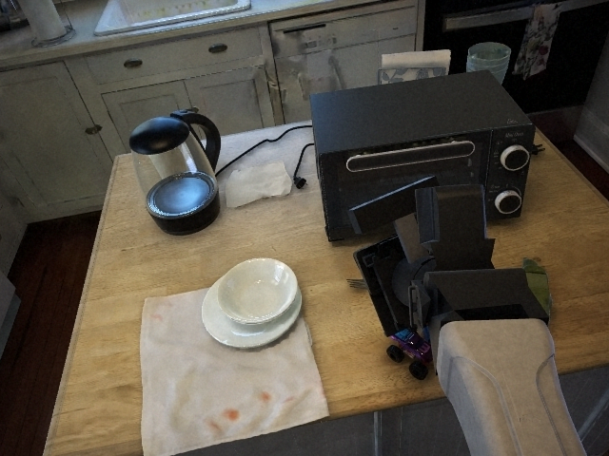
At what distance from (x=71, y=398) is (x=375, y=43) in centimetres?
179.9

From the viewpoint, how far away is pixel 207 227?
988 millimetres

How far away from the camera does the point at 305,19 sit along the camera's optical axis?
1907 mm

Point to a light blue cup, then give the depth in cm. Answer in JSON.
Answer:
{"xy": [484, 50], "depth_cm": 111.1}

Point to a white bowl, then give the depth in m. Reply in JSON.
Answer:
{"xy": [272, 294], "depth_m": 0.820}

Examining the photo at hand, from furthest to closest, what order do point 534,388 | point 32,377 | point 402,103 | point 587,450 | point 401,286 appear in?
point 32,377
point 587,450
point 402,103
point 401,286
point 534,388

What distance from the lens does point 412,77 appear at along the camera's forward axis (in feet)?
3.539

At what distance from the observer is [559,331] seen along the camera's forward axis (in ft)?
2.395

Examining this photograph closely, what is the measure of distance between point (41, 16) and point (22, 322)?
1259 millimetres

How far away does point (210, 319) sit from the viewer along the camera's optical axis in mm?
793

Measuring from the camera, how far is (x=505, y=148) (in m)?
0.796

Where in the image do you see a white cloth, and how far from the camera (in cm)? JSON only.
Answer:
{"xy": [246, 192], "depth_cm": 103.9}

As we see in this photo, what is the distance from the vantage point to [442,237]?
1.234 feet

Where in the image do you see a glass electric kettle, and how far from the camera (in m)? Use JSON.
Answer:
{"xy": [162, 167], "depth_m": 0.864}

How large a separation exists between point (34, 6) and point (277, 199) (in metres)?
1.434

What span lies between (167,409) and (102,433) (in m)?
0.099

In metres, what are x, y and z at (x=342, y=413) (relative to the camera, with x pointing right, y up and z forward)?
(0.054, -0.268, 0.681)

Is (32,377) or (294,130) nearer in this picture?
(294,130)

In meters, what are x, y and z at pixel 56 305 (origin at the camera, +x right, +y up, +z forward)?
(-1.096, -0.343, 2.070)

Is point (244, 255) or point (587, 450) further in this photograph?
point (587, 450)

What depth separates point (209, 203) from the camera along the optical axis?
95.6 centimetres
